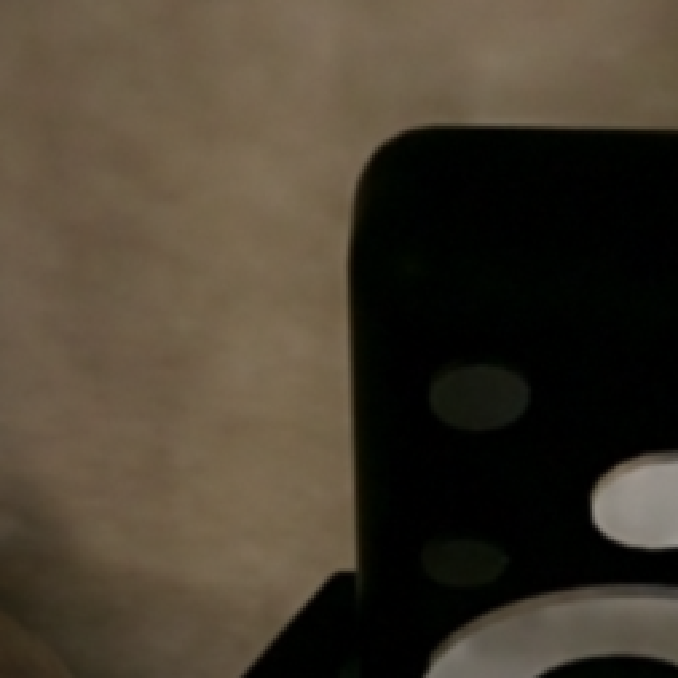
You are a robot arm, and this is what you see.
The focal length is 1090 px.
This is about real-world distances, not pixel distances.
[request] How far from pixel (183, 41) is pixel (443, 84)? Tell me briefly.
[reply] Approximately 24mm.
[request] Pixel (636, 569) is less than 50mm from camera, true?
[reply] no
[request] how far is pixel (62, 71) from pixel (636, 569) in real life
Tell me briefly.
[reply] roughly 67mm
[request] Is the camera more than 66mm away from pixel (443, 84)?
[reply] yes
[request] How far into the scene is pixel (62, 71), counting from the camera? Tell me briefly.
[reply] About 100mm.
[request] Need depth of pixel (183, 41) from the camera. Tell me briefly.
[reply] 97mm.
